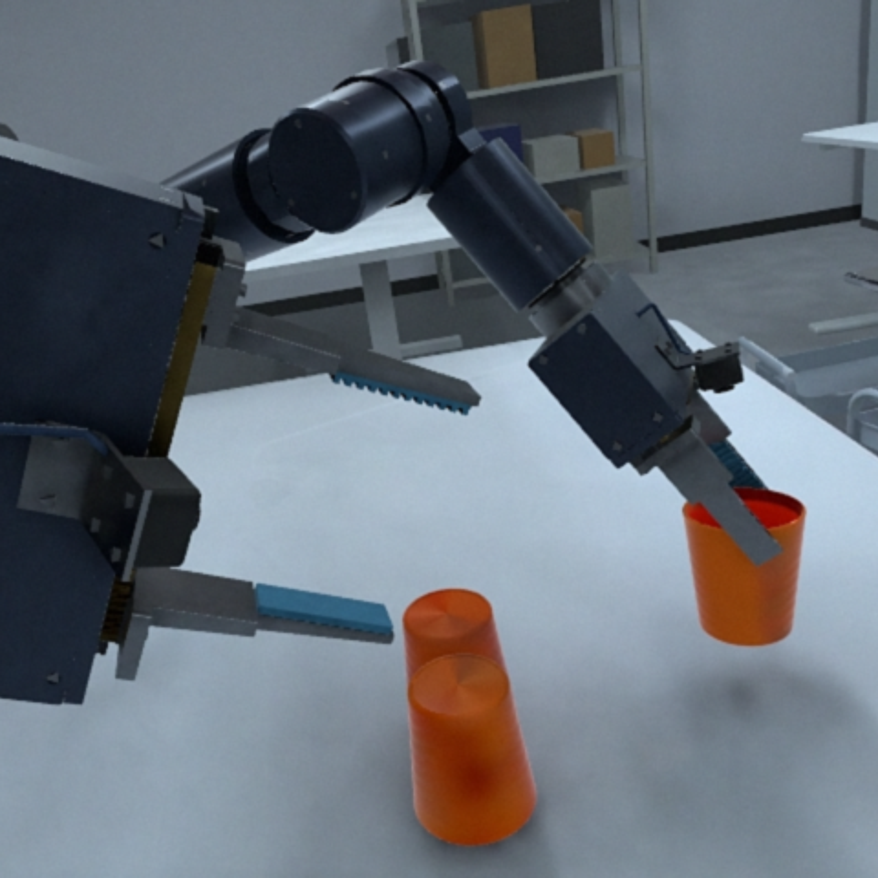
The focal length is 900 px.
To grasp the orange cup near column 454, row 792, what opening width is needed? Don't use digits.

Sixty millimetres.

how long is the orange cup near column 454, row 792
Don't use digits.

Ninety-seven millimetres.

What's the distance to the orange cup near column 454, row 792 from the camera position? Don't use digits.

Four hundred sixty-one millimetres.

